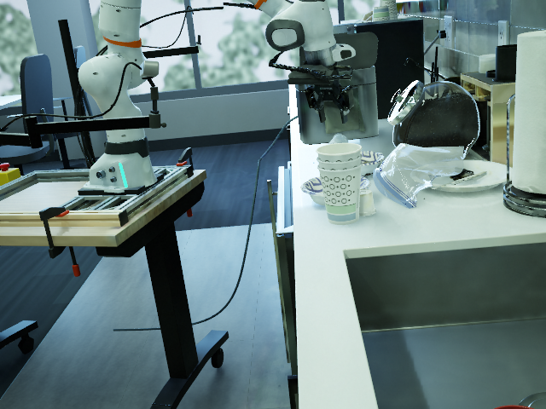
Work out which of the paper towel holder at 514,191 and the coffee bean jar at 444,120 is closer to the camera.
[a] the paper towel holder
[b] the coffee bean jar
[a] the paper towel holder
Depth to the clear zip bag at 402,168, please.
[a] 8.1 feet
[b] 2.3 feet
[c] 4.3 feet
[c] 4.3 feet
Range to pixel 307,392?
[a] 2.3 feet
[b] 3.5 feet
[a] 2.3 feet
